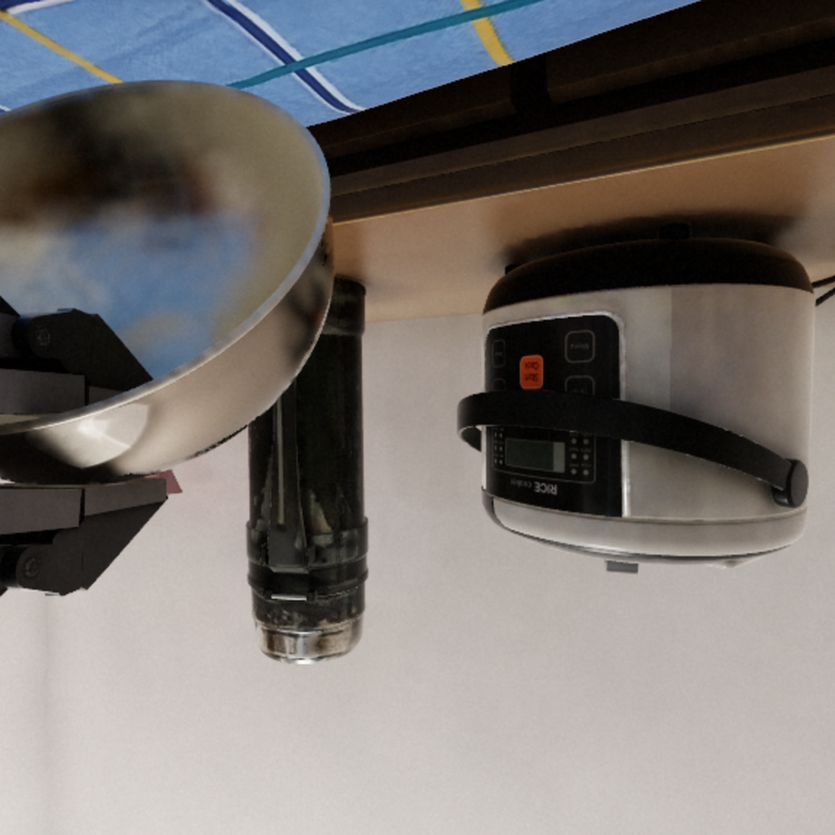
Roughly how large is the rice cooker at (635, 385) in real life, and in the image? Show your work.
Physical size: about 21.8 cm
Endpoints: (629, 573), (640, 240)
Size in pixels = sqrt((640 - 629)^2 + (573 - 240)^2) = 333 px
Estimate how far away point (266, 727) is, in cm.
91.8
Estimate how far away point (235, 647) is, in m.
0.94
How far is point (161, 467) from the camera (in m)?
0.14
